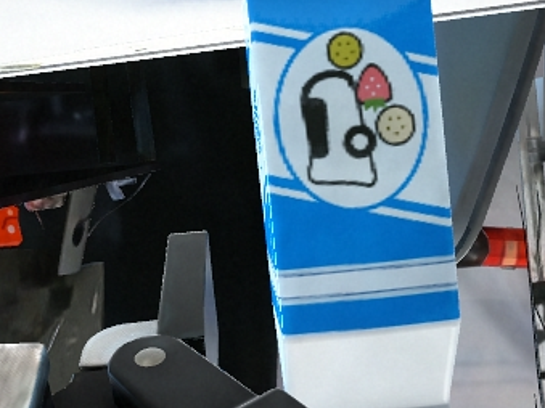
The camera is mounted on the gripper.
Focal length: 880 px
(1) Distance, point (203,405) to point (61,293)? Use millimetres. Answer in a sentence.
Solution: The Euclidean distance from point (203,405) to point (61,293) measures 1726 mm.
(2) how far between point (105,114) and point (518,34)
Use millimetres. Answer in a sentence.
Solution: distance from point (105,114) to point (518,34) is roughly 1297 mm
(3) Say which is nearer to the lens: point (203,405) or point (105,114). Answer in a sentence.
Solution: Between point (203,405) and point (105,114), the one that comes first in depth is point (203,405).
(4) Calculate the distance from point (463,240) to point (89,371). Use millimetres. Answer in a sentence.
Solution: The 3D distance between point (463,240) and point (89,371) comes to 713 mm.
(5) Tell me the distance from the viewpoint to point (315,16). Use millimetres. Answer in a sentence.
Solution: The image puts point (315,16) at a depth of 180 mm.
(6) What depth would a depth sensor at the camera report for point (61,293)? Use millimetres. Answer in a sentence.
Solution: The camera sees point (61,293) at a depth of 1775 mm.
(7) Give me the depth of point (463,240). Use millimetres. Answer in a sentence.
Solution: Along the camera's viewing axis, point (463,240) is 810 mm out.
(8) Of point (89,371) and point (518,34), which one is farther from the camera? Answer in a sentence.
Solution: Seen from the camera, of point (518,34) and point (89,371) the further one is point (518,34).
